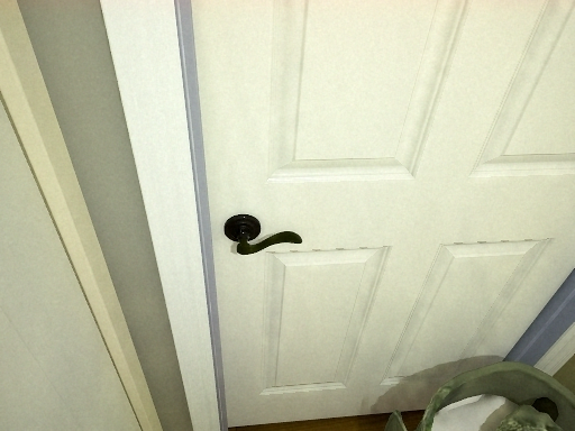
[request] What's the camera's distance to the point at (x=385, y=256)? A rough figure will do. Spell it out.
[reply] ninety-four centimetres
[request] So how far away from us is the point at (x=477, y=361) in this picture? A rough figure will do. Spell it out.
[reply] one hundred thirty-two centimetres
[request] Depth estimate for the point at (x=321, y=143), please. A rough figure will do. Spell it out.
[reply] seventy-one centimetres
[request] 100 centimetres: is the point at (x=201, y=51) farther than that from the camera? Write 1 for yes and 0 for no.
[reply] 0
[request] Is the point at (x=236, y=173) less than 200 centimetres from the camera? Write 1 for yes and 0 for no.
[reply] 1
